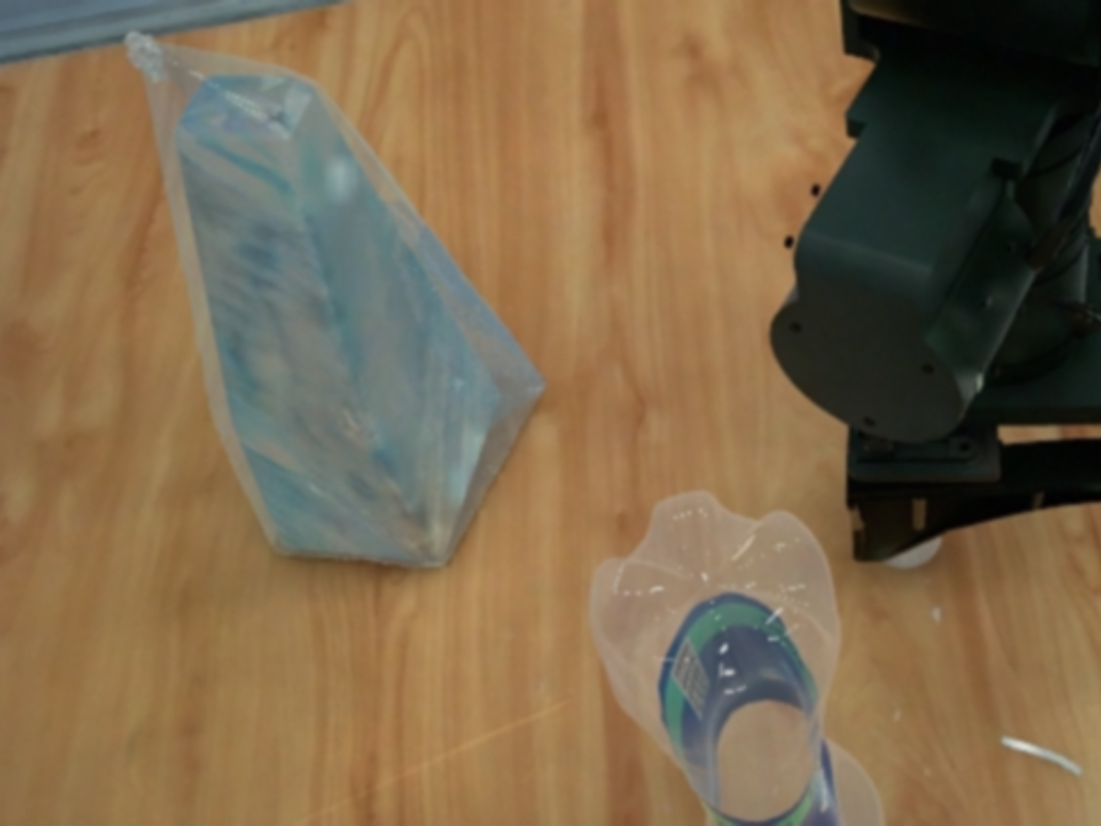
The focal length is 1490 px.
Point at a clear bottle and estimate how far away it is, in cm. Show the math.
Location: (696, 604)
Opposite edges: (614, 696), (839, 647)
Apparent size = √((839 − 614)² + (696 − 647)²) = 230 px
True size ≈ 5.5 cm
Distance from the camera = focal length × true size ÷ apparent size = 1490 × 5.5 ÷ 230 = 35.6 cm
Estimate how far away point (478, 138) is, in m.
0.812
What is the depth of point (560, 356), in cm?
70.6
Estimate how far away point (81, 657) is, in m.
0.637
